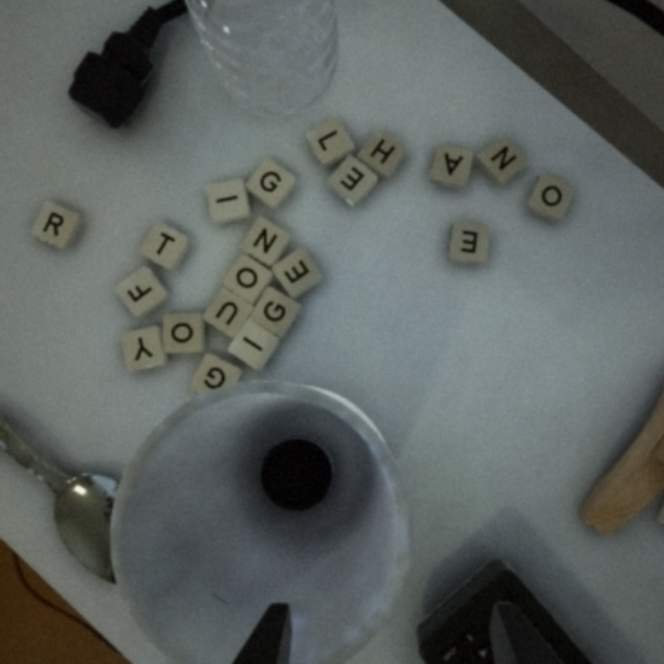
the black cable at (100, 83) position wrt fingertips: Left: 0.132 metres, up: 0.128 metres and forward: 0.178 metres
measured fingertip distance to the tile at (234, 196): 0.200 metres
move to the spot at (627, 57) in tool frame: Right: 0.149 metres, up: 0.150 metres and forward: 0.241 metres
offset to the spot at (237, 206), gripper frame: Left: 0.070 metres, up: 0.073 metres and forward: 0.168 metres
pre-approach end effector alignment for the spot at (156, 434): Left: 0.063 metres and up: 0.024 metres
